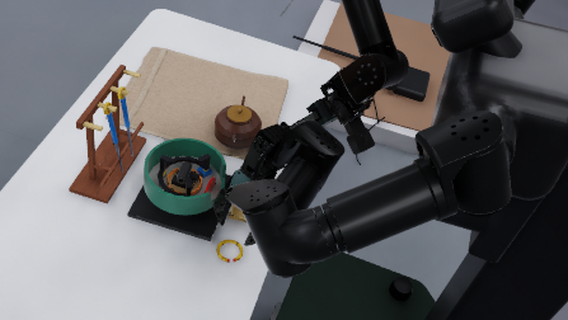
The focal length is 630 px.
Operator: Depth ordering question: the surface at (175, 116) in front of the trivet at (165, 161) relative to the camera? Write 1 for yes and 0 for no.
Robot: 0
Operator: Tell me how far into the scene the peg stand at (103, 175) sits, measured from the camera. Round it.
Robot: approximately 5 ft
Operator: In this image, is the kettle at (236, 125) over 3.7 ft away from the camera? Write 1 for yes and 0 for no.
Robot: 1
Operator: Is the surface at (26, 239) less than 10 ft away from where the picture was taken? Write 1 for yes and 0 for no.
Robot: 1
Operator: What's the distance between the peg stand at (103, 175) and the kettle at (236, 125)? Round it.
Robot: approximately 1 ft
